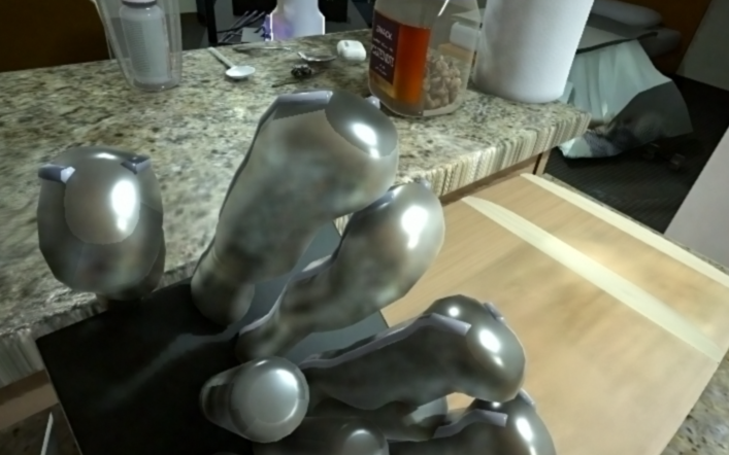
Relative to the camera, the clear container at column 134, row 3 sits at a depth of 513 millimetres.
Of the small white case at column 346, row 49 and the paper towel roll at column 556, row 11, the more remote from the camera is the small white case.
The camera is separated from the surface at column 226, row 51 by 735 millimetres.
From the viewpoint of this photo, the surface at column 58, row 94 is 560 millimetres away.
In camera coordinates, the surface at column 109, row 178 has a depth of 75 millimetres.
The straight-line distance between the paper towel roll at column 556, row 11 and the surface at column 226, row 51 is 494 millimetres.
